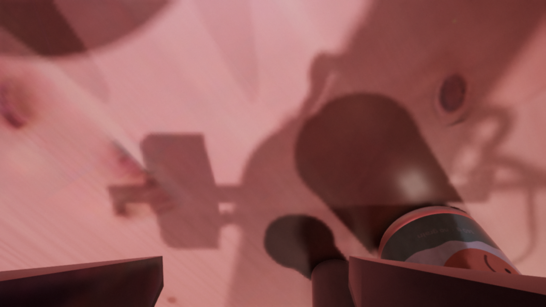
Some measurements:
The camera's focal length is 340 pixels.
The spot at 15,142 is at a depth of 15.2 cm.
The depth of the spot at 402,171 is 16.0 cm.
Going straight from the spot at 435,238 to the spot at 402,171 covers 3.3 cm.
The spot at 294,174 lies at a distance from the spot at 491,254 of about 8.8 cm.
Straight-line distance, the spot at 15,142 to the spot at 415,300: 17.1 cm.
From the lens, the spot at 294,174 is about 16.0 cm away.
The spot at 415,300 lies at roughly 6.6 cm from the camera.
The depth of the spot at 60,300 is 6.2 cm.
